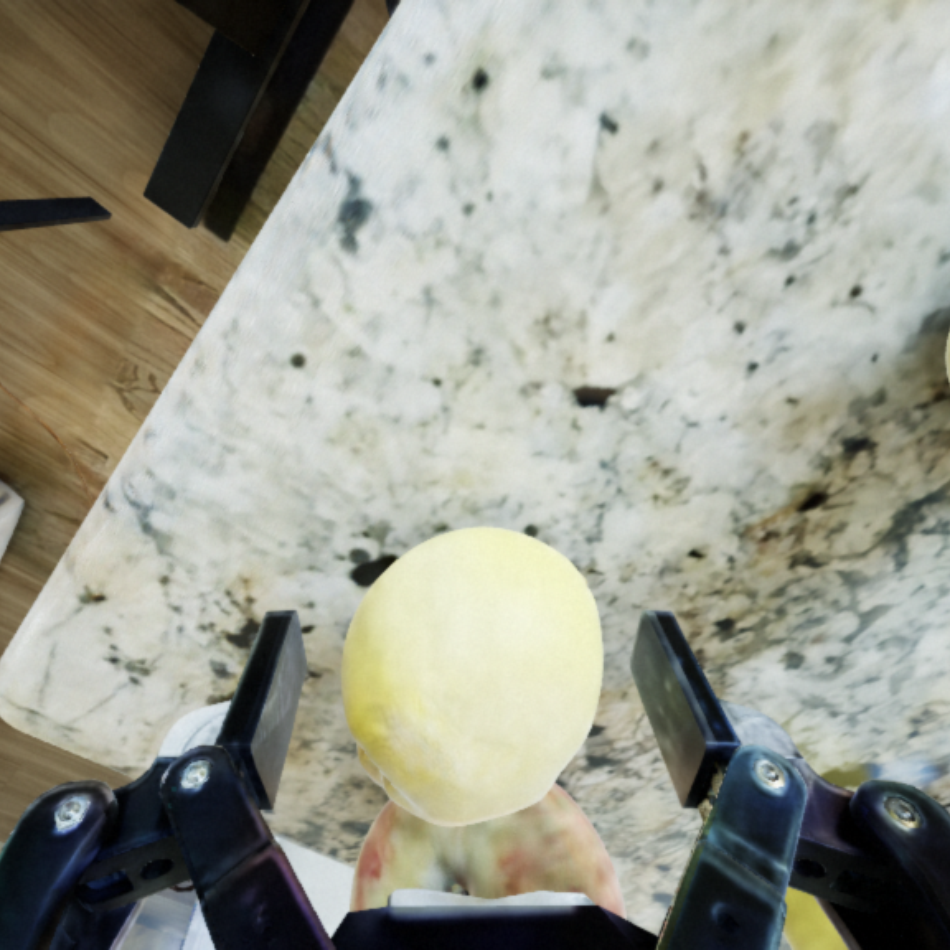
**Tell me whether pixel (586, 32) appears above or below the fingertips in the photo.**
In the photo, pixel (586, 32) is above the fingertips.

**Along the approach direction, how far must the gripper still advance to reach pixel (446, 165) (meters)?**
In the pointing direction, the distance still to close between the jaws and pixel (446, 165) is 0.009 meters.

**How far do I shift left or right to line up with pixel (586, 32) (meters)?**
With respect to the gripper tips, the lateral displacement of pixel (586, 32) is 0.019 meters to the right.

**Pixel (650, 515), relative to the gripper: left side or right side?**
To grasp pixel (650, 515), the jaws have to slide right.

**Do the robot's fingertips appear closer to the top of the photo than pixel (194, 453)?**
No.

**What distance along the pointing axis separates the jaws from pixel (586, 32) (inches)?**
Ignoring sideways offset, pixel (586, 32) is ahead of the fingertips along the gripper's pointing direction by 0.4 inches.

